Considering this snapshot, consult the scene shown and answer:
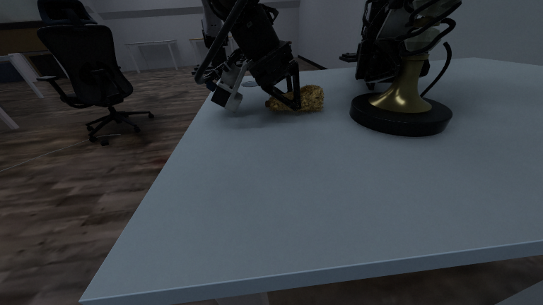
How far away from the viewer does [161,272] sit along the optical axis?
118 millimetres

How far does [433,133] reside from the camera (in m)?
0.232

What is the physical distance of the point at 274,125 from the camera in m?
0.288

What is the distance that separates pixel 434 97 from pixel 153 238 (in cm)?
48.8

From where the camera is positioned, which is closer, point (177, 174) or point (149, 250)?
point (149, 250)

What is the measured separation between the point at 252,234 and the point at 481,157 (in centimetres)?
25.7

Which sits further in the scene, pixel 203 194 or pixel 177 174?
pixel 177 174

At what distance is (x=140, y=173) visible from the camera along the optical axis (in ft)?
4.739

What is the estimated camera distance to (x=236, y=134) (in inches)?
10.64

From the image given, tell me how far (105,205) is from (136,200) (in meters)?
0.189

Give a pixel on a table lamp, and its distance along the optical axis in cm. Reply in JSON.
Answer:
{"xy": [416, 110], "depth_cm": 24.1}

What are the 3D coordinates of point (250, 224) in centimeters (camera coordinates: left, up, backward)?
(1.7, -5.8, -14.4)

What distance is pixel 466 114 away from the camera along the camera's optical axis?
0.282 m

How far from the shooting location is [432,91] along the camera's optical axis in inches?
14.80

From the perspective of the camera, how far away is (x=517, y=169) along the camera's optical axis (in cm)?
17.7

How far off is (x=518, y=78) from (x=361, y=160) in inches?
21.72

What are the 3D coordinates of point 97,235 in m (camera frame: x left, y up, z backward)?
(0.981, -0.468, -1.007)

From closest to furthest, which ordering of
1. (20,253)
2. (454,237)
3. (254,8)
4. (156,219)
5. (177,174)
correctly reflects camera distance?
(454,237)
(156,219)
(177,174)
(254,8)
(20,253)
